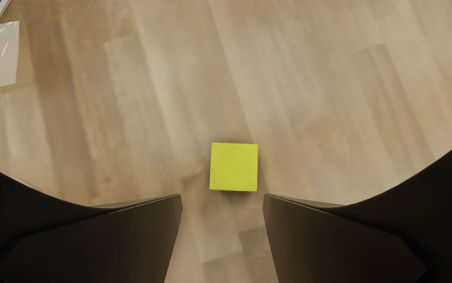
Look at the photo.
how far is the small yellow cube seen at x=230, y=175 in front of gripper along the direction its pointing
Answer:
approximately 0.8 centimeters
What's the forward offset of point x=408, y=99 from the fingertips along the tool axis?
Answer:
approximately 5.7 centimeters
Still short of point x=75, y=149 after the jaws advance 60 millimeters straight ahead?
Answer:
nope
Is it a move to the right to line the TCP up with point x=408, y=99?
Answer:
yep
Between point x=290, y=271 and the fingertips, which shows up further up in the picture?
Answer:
the fingertips
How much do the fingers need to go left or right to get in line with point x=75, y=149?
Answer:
left: 10.0 centimeters
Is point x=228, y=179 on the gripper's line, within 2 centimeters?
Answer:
yep
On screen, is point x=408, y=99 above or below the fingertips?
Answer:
above
